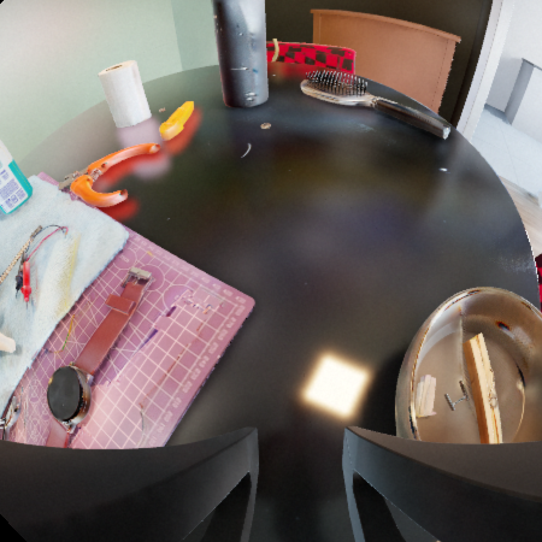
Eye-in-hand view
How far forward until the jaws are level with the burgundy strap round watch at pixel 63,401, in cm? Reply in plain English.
The fingertips would draw level with the burgundy strap round watch at pixel 63,401 after a forward move of 4.7 centimetres.
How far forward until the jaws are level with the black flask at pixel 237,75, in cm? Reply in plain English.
The fingertips would draw level with the black flask at pixel 237,75 after a forward move of 19.7 centimetres.
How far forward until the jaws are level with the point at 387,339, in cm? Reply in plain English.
The fingertips would draw level with the point at 387,339 after a forward move of 9.0 centimetres.
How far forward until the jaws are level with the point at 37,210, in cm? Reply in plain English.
The fingertips would draw level with the point at 37,210 after a forward move of 14.5 centimetres.
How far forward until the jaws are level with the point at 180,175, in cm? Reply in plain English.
The fingertips would draw level with the point at 180,175 after a forward move of 16.9 centimetres.
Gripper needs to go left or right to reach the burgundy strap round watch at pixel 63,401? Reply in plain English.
To bring the tool in line with the burgundy strap round watch at pixel 63,401, nudge it left.
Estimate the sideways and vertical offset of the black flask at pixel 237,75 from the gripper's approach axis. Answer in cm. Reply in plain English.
To line the gripper up with the black flask at pixel 237,75 in its own frame, it should move 8.0 centimetres left and 32.5 centimetres up.
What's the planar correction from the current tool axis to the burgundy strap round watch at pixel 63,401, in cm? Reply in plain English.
To line the gripper up with the burgundy strap round watch at pixel 63,401 in its own frame, it should move 14.7 centimetres left and 3.1 centimetres down.
